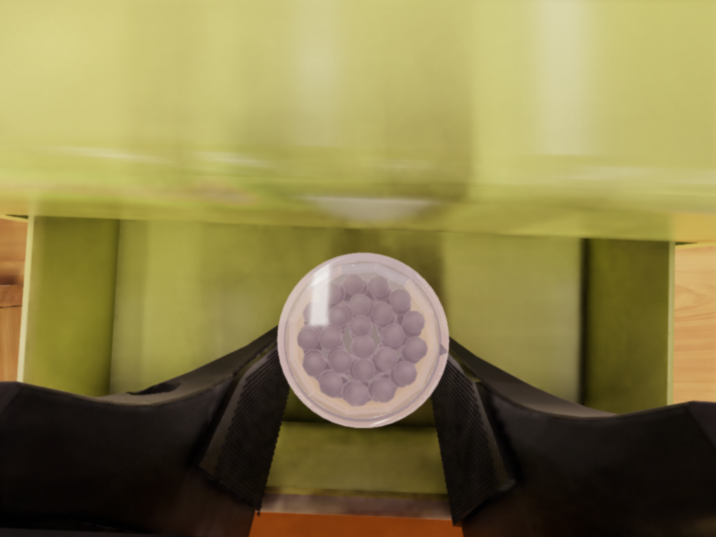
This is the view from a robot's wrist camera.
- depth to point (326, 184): 0.066 m
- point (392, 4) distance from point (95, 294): 0.169 m
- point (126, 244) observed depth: 0.163 m
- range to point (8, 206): 0.097 m
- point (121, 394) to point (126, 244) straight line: 0.126 m
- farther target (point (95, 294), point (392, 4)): Point (95, 294)
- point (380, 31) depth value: 0.063 m
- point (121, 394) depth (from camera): 0.066 m
